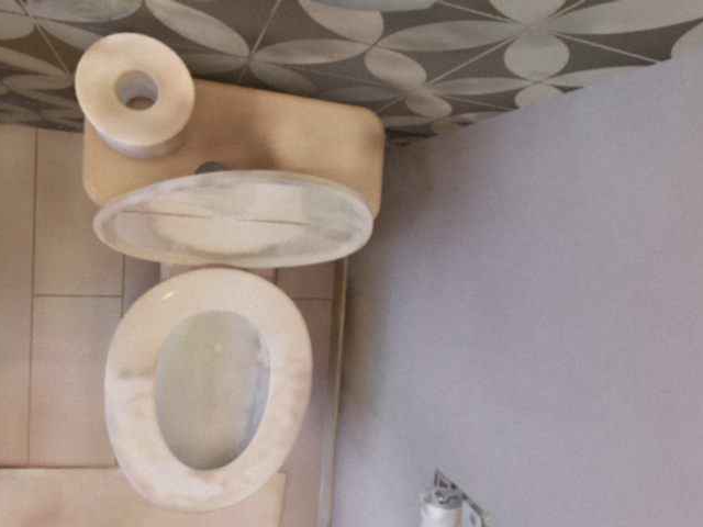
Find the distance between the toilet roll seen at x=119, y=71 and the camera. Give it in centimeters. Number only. 45
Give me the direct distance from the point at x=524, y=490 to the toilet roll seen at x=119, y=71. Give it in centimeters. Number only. 71
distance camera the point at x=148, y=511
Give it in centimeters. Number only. 126
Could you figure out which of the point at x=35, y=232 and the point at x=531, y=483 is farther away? point at x=35, y=232
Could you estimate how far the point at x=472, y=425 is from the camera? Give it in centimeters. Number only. 77
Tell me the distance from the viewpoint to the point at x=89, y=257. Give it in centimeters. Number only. 116
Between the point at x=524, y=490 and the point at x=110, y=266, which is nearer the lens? point at x=524, y=490
